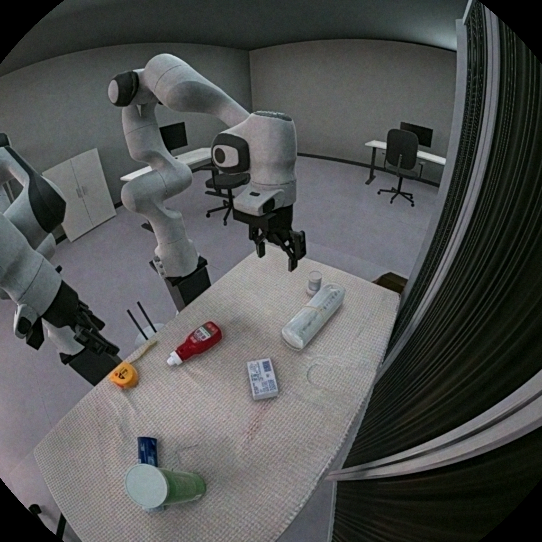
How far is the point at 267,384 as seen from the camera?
0.491m

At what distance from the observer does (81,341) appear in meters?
0.273

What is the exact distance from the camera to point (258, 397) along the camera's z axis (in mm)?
480

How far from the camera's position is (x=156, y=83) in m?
0.365

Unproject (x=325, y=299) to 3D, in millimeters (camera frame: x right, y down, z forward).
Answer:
(153, 79, 642)

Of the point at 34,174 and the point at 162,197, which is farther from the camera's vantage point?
the point at 162,197

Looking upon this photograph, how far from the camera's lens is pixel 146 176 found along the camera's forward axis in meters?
0.596

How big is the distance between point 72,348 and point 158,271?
443mm

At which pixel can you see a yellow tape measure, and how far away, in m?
[120, 378], 0.481 m

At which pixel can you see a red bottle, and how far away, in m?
(199, 343), 0.571 m

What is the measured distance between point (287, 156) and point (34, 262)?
0.441 meters

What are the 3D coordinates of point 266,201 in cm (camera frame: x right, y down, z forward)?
(-0.8, -12.0, 39.4)

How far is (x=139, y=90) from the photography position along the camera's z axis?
0.408 metres

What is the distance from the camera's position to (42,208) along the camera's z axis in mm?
235

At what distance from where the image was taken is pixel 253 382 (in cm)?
49.4

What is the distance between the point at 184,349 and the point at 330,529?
0.922m

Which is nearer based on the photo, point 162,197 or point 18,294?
point 18,294

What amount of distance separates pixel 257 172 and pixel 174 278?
564mm
